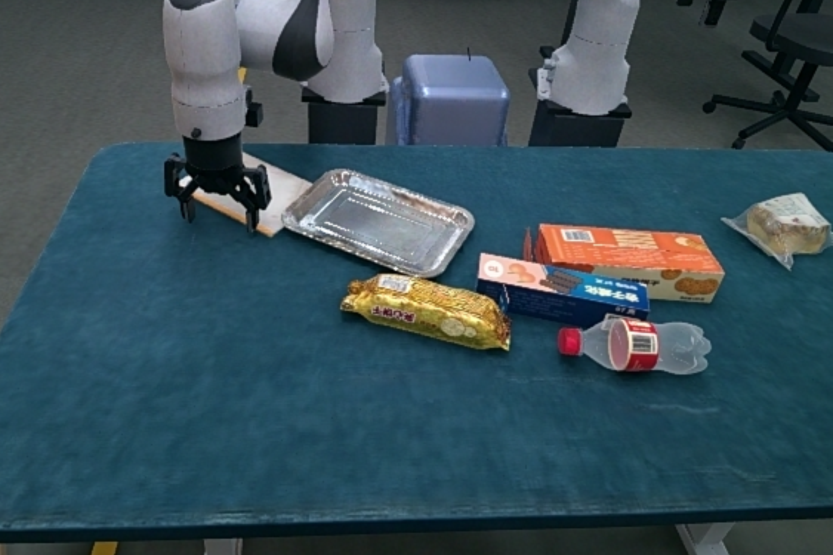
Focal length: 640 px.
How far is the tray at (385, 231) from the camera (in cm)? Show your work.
Real span ≈ 25.7 cm
Edge pixels: (299, 196), (458, 249)
Span in the image = sqrt((458 - 299)^2 + (249 - 196)^2) = 168 px
Distance from the camera = focal length * real span / span in the image = 640 * 25.7 / 168 = 97.9 cm
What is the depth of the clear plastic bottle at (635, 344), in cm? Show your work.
Real span ≈ 14.2 cm
Edge pixels: (581, 341), (710, 350)
Span in the image = sqrt((710 - 581)^2 + (350 - 341)^2) = 129 px
Distance from the camera = focal length * real span / span in the image = 640 * 14.2 / 129 = 70.4 cm
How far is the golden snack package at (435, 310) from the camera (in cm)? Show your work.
Real span ≈ 20.6 cm
Edge pixels: (348, 288), (510, 329)
Span in the image = sqrt((510 - 348)^2 + (329 - 288)^2) = 167 px
Distance from the camera = focal length * real span / span in the image = 640 * 20.6 / 167 = 78.9 cm
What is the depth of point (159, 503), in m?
0.600
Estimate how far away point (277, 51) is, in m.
0.785
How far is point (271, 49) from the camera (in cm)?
78.8
